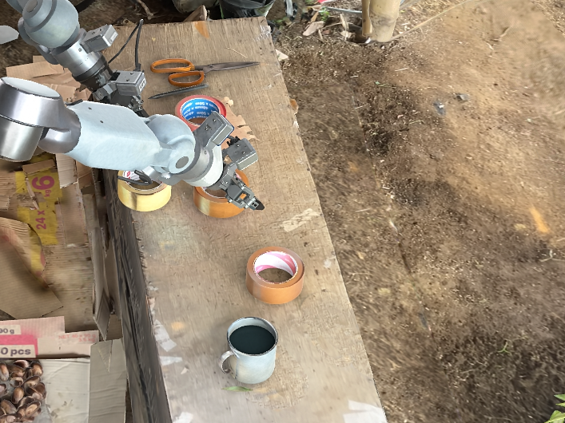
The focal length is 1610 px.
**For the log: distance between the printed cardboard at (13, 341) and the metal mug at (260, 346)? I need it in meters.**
around 0.6 m

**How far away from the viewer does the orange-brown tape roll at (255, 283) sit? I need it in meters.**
around 2.9 m

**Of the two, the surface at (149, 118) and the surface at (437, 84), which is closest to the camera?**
the surface at (149, 118)

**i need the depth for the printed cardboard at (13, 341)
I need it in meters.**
around 3.1 m

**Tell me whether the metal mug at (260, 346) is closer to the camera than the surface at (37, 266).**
yes

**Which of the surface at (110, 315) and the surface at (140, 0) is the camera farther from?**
the surface at (140, 0)

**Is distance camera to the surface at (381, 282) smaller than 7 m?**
yes

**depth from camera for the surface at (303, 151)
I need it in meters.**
around 3.2 m

